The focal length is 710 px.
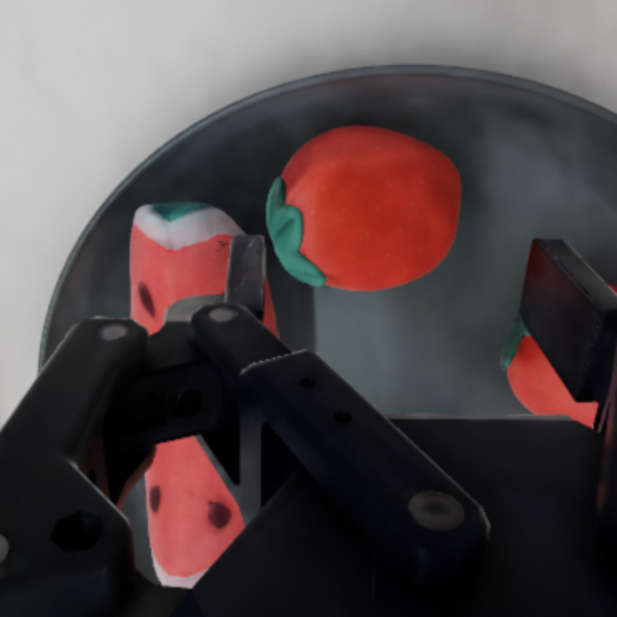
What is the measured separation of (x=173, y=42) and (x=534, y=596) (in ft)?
0.683

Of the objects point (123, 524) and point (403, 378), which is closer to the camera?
point (123, 524)

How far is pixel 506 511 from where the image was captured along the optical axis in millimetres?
90

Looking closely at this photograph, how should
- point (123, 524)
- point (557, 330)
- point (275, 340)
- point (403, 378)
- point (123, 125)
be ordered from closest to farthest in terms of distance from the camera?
point (123, 524)
point (275, 340)
point (557, 330)
point (123, 125)
point (403, 378)

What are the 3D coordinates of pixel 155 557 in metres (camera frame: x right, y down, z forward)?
(-0.053, 0.086, 0.246)

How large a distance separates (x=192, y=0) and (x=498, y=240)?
0.130 meters

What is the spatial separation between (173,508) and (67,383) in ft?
0.453

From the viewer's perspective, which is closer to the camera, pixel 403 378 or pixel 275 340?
pixel 275 340

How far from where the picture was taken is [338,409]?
9.4 centimetres

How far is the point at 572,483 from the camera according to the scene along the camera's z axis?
0.095 meters

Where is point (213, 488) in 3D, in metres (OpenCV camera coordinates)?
(-0.031, 0.059, 0.232)

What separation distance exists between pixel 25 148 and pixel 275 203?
106 millimetres

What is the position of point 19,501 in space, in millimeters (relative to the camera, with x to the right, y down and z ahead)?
(-34, 23, 83)

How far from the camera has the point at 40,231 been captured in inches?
10.38

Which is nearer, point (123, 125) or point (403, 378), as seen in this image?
point (123, 125)

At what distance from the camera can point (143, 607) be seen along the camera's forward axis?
8.1cm

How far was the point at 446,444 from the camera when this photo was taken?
0.101m

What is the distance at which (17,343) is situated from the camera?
0.929 feet

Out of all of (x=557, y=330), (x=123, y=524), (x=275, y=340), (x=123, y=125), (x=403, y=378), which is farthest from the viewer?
(x=403, y=378)

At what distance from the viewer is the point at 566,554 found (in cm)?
8.4

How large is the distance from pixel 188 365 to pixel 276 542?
0.044 metres

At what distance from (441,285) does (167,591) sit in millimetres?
184

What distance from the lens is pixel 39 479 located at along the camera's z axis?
8.6 cm
